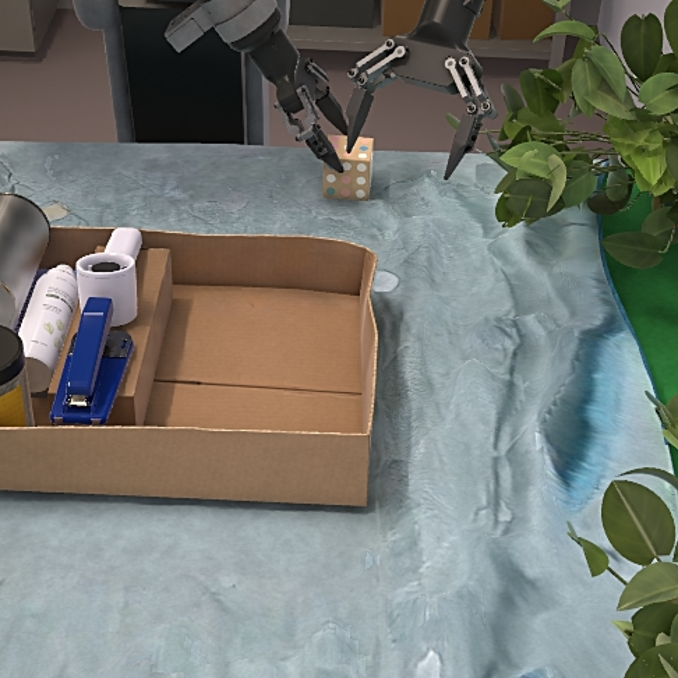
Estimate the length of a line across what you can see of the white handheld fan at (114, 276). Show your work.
Actual size ≈ 5.6 cm
Endpoints: (76, 273), (136, 278)
Size in pixels = √((136 - 76)² + (278 - 273)²) = 60 px
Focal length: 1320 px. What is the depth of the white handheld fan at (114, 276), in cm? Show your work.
Distance = focal length × actual size / size in pixels = 1320 × 5.6 / 60 = 123.2 cm
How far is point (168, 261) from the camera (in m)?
1.38
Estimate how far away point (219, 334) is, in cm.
137.6
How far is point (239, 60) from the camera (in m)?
1.74
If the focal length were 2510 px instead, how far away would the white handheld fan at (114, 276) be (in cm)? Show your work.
Distance = focal length × actual size / size in pixels = 2510 × 5.6 / 60 = 234.3 cm
